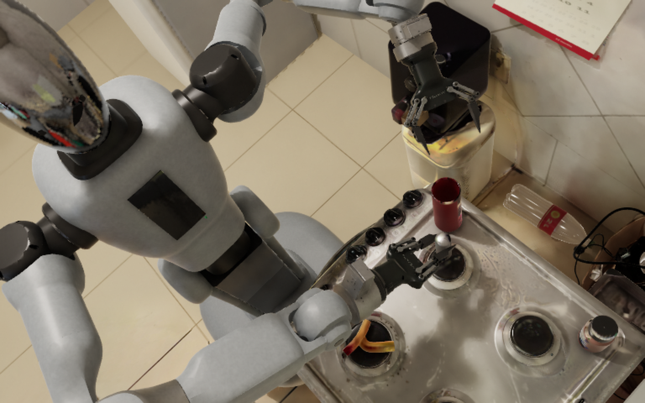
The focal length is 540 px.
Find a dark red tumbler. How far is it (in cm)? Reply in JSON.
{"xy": [443, 189], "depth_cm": 110.3}
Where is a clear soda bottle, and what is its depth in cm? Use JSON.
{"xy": [560, 222], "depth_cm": 189.0}
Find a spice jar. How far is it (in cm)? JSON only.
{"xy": [585, 337], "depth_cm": 96.3}
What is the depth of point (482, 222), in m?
1.154
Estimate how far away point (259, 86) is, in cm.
95.1
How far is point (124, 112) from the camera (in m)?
0.852
